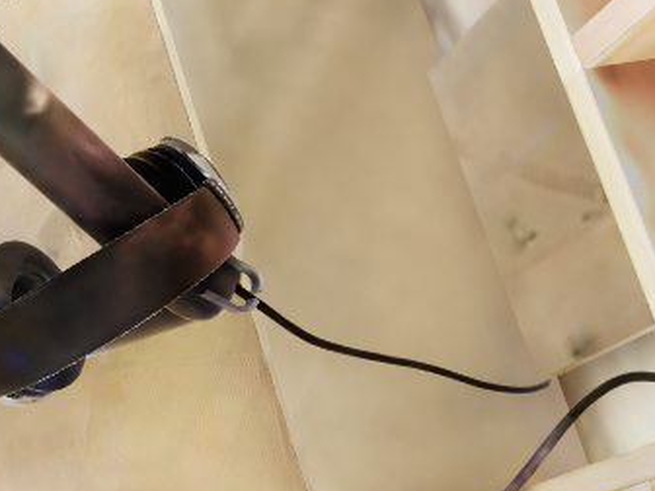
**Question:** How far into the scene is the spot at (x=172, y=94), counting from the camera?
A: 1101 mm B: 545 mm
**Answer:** A

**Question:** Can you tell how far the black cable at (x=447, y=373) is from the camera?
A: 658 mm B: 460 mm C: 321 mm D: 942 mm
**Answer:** D

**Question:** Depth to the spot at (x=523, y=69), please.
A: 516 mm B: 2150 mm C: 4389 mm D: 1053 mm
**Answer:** D

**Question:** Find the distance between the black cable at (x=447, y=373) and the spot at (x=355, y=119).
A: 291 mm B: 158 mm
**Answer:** A

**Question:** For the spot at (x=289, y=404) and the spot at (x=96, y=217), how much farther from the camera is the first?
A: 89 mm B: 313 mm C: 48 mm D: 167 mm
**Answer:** B

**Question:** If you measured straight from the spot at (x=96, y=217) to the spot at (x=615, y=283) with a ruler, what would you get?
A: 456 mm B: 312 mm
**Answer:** A

